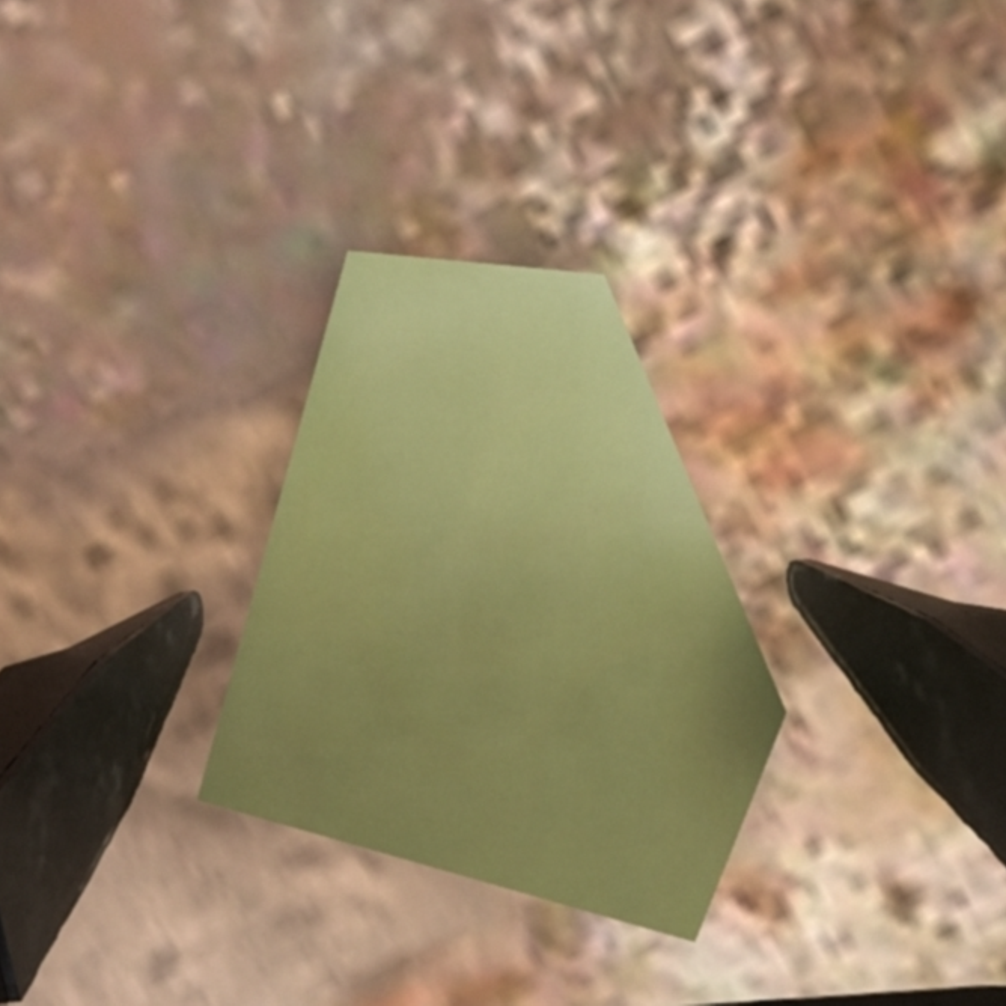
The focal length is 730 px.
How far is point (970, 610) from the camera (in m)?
0.090
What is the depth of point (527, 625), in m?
0.127
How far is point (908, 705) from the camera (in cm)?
9.2
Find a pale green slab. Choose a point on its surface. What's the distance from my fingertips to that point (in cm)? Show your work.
Where the fingertips would meet: pixel (488, 563), depth ≈ 13.5 cm
Pale green slab: pixel (530, 615), depth ≈ 12.6 cm
Ahead = object depth - fingertip depth = 12.6 - 13.5 = -0.9 cm
Right of the fingertips ≈ 0.7 cm
Down from the fingertips ≈ 0.7 cm
Total distance = √(ahead² + right² + down²) = √((-0.9)² + 0.7² + 0.7²) = 1.3 cm
